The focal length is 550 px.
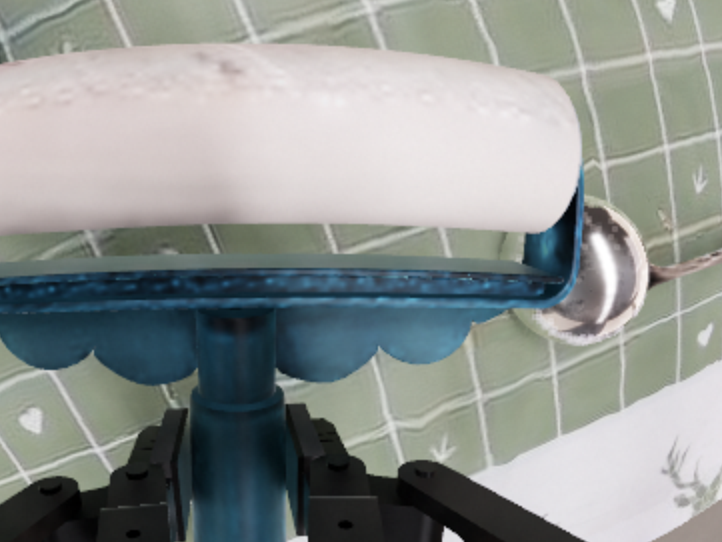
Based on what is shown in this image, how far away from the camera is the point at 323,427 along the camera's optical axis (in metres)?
0.143

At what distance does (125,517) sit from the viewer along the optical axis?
3.04 inches

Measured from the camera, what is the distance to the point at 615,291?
230 millimetres

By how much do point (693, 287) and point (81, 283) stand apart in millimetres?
329

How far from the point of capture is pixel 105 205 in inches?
4.16

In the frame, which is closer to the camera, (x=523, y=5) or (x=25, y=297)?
(x=25, y=297)

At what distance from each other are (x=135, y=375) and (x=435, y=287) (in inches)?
3.08

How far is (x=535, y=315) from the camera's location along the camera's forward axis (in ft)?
0.824

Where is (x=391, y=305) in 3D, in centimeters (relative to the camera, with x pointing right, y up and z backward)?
(0.7, -0.8, -12.7)

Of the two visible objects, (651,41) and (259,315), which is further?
(651,41)

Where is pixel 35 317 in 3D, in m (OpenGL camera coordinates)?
(-0.080, -0.009, -0.118)

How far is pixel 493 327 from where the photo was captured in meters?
0.273

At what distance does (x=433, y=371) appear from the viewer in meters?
0.271

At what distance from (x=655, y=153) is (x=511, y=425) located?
171 mm

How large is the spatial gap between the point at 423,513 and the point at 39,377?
0.205 m

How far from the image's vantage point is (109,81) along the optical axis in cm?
9.8

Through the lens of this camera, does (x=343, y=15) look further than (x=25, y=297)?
Yes
